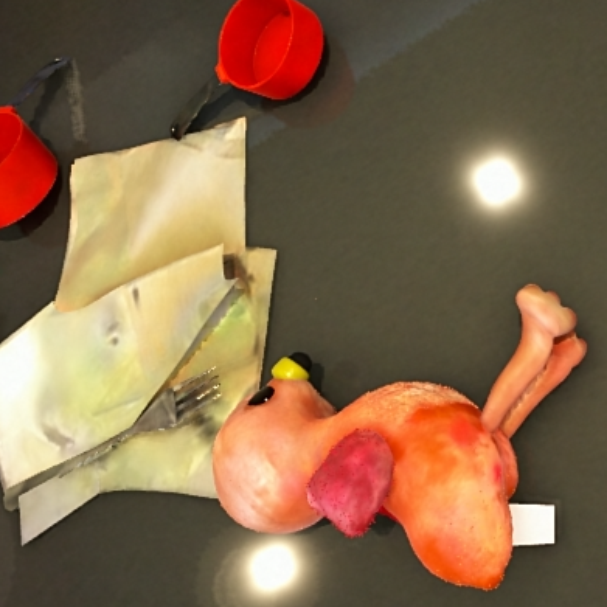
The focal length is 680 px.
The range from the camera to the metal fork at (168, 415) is 48.0cm.
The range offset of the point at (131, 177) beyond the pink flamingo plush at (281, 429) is 16.4cm.
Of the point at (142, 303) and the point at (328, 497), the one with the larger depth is the point at (142, 303).
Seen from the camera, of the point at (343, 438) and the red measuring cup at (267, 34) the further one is the red measuring cup at (267, 34).
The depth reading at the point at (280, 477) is 37.5cm.
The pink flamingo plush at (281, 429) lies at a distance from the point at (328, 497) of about 5.3cm.
